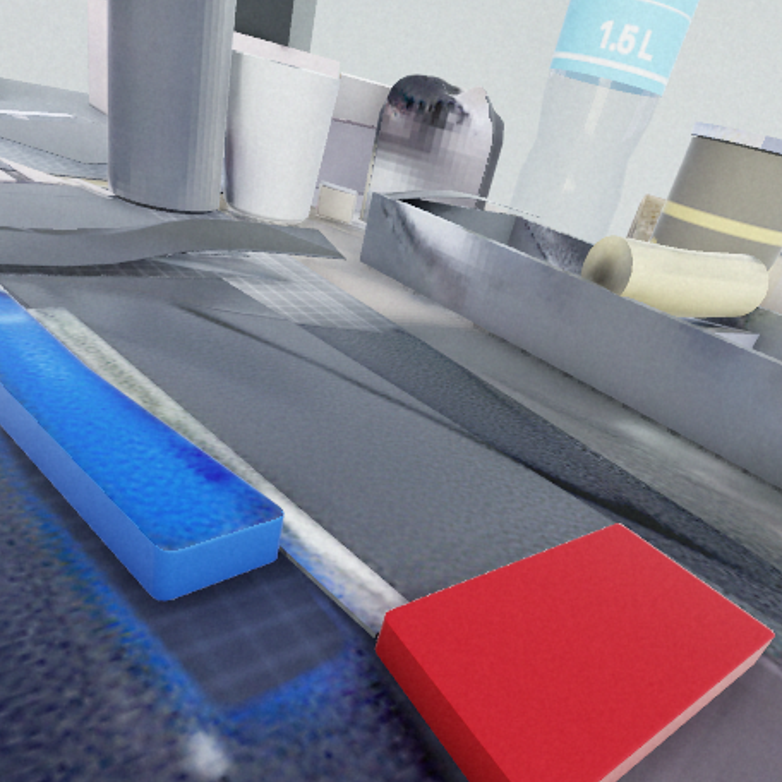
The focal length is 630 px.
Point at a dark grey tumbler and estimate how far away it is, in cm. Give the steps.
Position in the image: (162, 4)
Edges: (106, 10), (234, 10)
Size in the image = 234 - 106 = 128 px
True size: about 7.5 cm
Distance from the camera = focal length * true size / size in the image = 630 * 7.5 / 128 = 36.9 cm
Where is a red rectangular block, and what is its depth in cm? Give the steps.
Position in the image: (602, 681)
Edges: (498, 567), (653, 749)
Size in the image = sqrt((653 - 498)^2 + (749 - 567)^2) = 239 px
True size: about 4.9 cm
Distance from the camera = focal length * true size / size in the image = 630 * 4.9 / 239 = 12.9 cm
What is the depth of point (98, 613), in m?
0.130
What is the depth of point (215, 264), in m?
0.350
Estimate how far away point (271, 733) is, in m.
0.115
